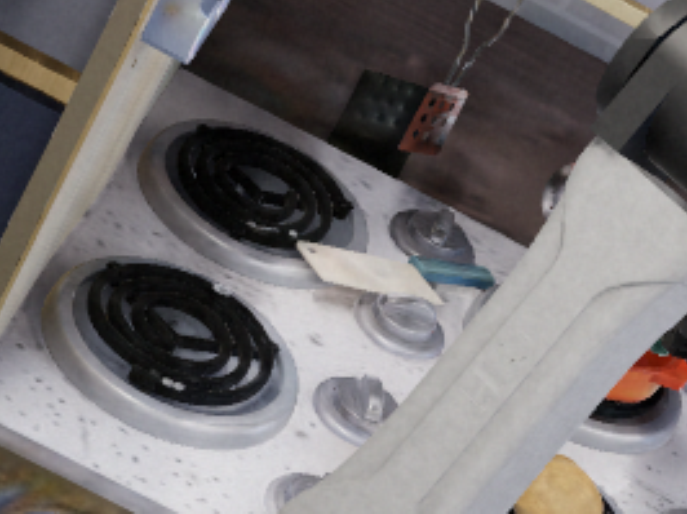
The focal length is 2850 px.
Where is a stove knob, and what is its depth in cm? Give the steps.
Location: (437, 226)
Edges: (412, 216), (467, 244)
Apparent size = √((467 - 412)² + (244 - 216)²) = 62 px
Actual size ≈ 3.6 cm
Depth = focal length × actual size / apparent size = 2850 × 3.6 / 62 = 165.5 cm
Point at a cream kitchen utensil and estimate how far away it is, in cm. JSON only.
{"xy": [399, 275], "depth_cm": 159.0}
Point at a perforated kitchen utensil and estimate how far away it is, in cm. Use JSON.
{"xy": [450, 96], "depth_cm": 161.6}
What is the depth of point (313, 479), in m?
1.400
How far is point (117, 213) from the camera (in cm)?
152.6
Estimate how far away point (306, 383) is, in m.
1.484
